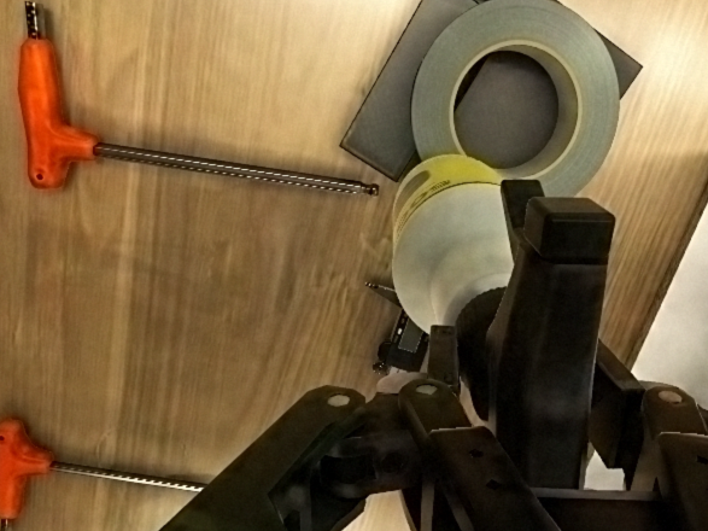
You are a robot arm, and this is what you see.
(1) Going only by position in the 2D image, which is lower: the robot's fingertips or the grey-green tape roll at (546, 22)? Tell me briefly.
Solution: The robot's fingertips are lower in the 2D image.
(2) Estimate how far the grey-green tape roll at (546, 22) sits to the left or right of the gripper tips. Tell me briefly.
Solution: From here, 51 mm right.
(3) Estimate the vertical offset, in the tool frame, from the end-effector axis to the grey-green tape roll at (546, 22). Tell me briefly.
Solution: 106 mm up.
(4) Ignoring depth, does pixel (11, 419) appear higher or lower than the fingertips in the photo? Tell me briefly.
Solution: In the photo, pixel (11, 419) appears lower than the fingertips.
